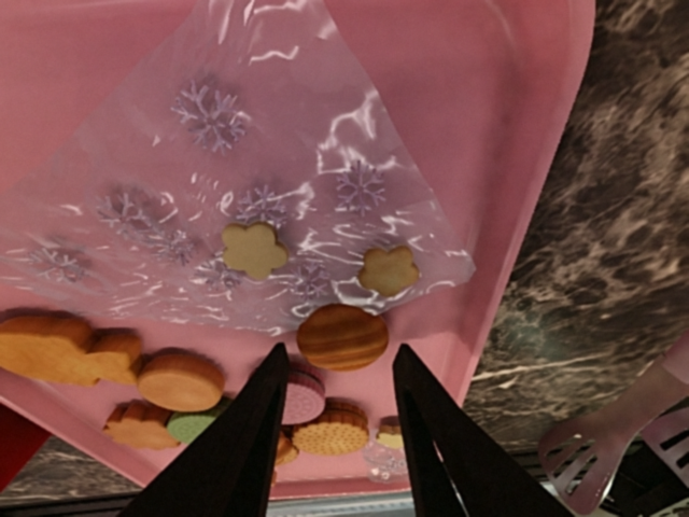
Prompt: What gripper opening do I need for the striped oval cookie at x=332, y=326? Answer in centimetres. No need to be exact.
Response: ~4 cm

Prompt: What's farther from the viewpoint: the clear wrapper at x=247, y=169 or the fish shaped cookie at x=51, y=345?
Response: The fish shaped cookie

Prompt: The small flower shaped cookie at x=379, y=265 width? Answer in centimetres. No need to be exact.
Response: ~2 cm

